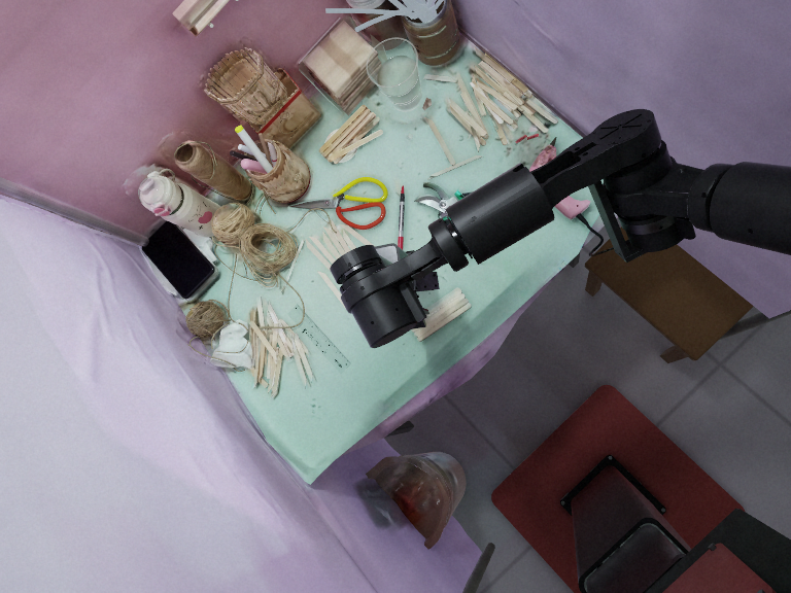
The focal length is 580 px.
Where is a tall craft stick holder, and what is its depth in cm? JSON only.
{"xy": [272, 95], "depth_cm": 103.2}
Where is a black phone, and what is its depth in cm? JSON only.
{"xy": [177, 245], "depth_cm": 117.8}
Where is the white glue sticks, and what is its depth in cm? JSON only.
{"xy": [427, 7], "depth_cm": 100.7}
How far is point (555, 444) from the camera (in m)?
1.622
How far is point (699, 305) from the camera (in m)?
1.281
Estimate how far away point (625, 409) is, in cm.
158.8
